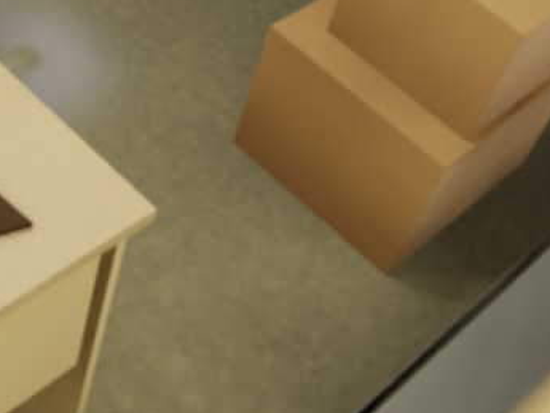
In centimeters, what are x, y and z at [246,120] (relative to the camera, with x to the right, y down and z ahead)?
(-6.8, -20.4, 264.3)

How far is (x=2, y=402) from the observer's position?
167.8 cm

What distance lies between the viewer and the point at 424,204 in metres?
2.378

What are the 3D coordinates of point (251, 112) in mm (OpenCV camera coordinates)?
(-56, -221, 2618)

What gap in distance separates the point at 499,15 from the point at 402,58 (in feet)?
0.883

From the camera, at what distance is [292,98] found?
249.8 centimetres

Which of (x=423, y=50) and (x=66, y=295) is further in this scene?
(x=423, y=50)

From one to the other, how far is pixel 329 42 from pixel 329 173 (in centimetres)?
29.6

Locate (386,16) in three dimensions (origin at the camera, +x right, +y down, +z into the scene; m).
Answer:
(0.233, -0.397, 2.338)

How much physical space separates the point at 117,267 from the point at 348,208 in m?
1.030

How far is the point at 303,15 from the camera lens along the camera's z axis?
2487mm

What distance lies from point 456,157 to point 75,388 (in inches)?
36.87

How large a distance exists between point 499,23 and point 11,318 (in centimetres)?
114.0

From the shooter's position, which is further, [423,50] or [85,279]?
[423,50]

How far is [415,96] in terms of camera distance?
238.8cm

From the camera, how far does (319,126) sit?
2.483 metres

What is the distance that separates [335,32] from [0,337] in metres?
1.206

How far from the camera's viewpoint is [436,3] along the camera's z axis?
223.6 cm

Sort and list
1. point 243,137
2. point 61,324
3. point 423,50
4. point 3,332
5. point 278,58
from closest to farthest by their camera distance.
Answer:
point 3,332 < point 61,324 < point 423,50 < point 278,58 < point 243,137

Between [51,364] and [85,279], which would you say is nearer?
[85,279]

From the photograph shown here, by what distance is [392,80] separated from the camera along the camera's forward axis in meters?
2.410

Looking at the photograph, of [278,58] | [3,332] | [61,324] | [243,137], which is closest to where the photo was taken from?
[3,332]

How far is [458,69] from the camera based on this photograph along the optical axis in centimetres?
227.6
